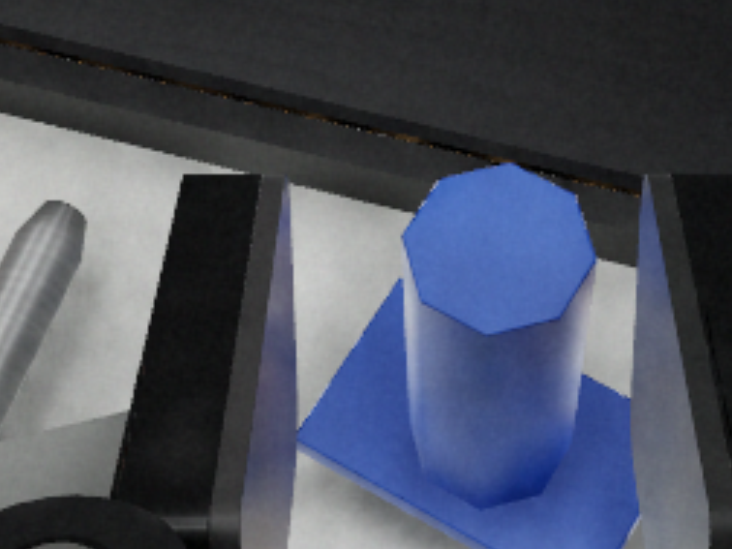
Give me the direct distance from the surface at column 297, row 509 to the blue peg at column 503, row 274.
5.0cm

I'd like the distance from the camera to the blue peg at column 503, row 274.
14.6cm

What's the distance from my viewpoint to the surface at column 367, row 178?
19.7cm

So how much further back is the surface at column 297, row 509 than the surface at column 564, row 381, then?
2.9cm

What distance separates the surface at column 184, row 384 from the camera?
11.1cm

